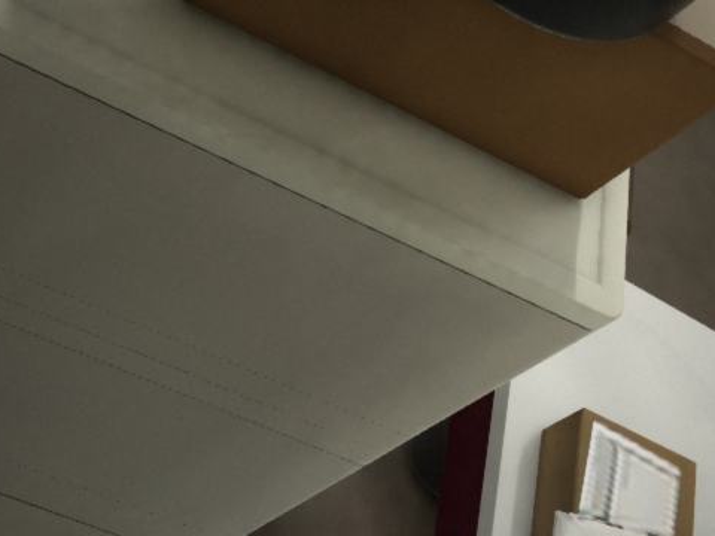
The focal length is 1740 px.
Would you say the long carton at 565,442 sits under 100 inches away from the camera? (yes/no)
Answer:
Yes.
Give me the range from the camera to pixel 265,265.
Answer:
Around 42.7 inches.
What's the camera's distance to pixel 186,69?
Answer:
Around 38.7 inches.
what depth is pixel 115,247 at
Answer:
Around 42.8 inches.
